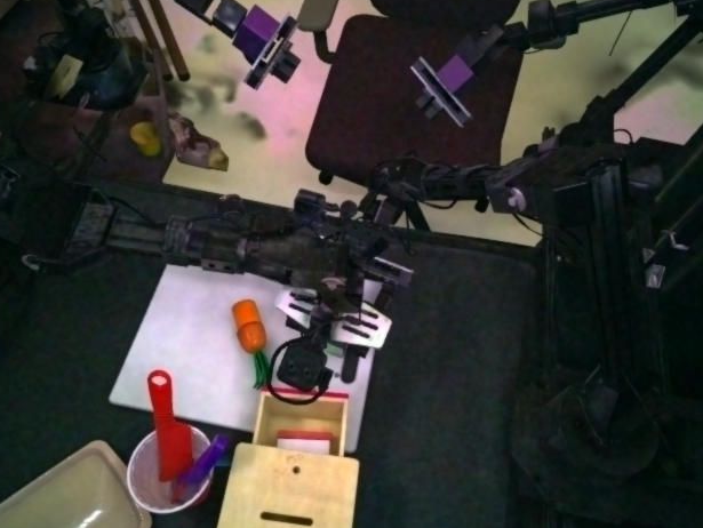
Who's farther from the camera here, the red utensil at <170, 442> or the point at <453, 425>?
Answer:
The point at <453, 425> is more distant.
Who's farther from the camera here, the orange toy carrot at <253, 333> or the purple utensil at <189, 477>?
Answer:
The orange toy carrot is more distant.
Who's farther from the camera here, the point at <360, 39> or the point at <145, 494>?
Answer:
The point at <360, 39> is more distant.
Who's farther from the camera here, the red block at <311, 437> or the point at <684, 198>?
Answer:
The point at <684, 198> is more distant.
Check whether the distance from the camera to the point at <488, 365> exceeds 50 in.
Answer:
no
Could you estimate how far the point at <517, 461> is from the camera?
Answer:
28.2 in or so.
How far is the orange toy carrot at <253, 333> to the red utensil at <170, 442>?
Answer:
7.5 in or so.
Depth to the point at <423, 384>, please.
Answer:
Roughly 31.8 in from the viewpoint.
